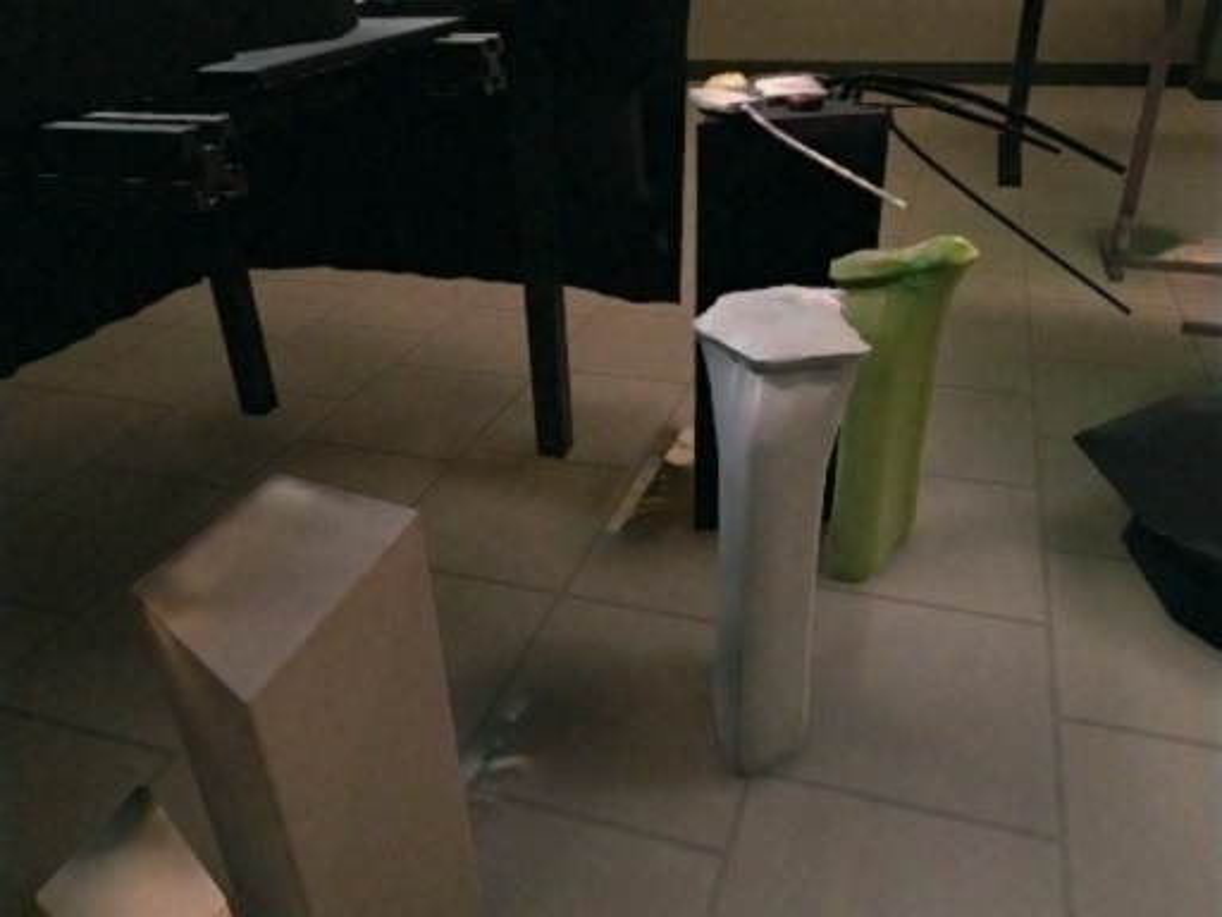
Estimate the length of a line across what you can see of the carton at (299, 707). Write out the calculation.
True size ~ 18.8 cm
Opposite edges: (177, 727), (445, 684)
Size in pixels = sqrt((445 - 177)**2 + (727 - 684)**2) = 271 px
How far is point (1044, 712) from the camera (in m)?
1.119
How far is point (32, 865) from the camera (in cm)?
98.8
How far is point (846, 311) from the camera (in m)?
1.161
